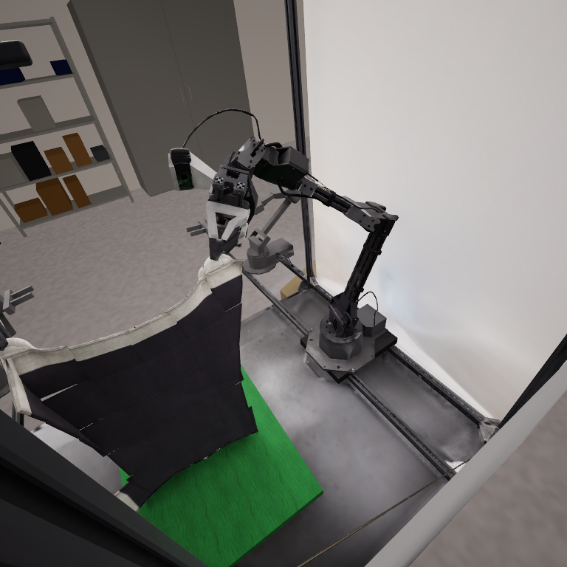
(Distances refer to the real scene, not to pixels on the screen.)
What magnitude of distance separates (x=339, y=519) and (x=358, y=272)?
1.816 ft

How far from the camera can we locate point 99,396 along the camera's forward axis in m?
0.458

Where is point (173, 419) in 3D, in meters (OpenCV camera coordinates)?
(-0.198, 0.246, 0.571)

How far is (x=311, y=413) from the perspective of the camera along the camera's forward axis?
2.806 ft

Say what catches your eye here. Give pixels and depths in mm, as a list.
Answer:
- garment (138,380): 479 mm

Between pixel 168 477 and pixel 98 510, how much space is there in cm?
71.5

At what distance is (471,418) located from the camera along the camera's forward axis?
0.795 metres

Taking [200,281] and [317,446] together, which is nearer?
[200,281]

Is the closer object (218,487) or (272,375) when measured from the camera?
(218,487)

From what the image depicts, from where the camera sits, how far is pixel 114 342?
0.409 metres

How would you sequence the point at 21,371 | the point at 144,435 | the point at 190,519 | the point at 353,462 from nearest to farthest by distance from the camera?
the point at 21,371, the point at 144,435, the point at 190,519, the point at 353,462

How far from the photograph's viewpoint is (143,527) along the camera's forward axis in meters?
0.074

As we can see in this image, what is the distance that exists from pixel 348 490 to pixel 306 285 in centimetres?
72.0

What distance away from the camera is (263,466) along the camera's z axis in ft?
2.292

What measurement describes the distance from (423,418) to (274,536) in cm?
44.7

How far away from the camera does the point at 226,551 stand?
592mm

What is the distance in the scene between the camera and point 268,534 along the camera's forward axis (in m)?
0.606

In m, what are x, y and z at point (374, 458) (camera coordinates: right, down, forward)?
(0.217, 0.418, 0.753)
